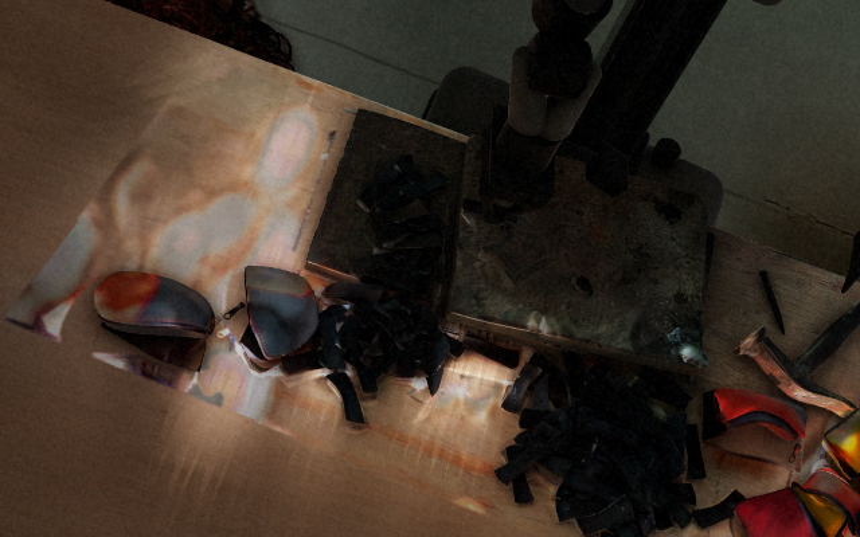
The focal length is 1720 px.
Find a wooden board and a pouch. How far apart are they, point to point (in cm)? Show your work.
Wooden board: at (337, 231), depth ≈ 175.9 cm
Pouch: at (133, 314), depth ≈ 163.3 cm
Offset in the image plane ≈ 20.5 cm
Depth offset = 175.9 - 163.3 = 12.6 cm
Total distance = √(offset in the image plane² + depth offset²) = √(20.5² + 12.6²) = 24.1 cm
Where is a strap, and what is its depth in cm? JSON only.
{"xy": [423, 185], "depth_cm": 180.7}
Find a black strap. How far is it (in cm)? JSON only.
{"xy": [694, 461], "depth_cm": 174.4}
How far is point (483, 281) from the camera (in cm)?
175.2
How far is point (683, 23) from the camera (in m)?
2.202
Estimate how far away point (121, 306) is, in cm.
164.0
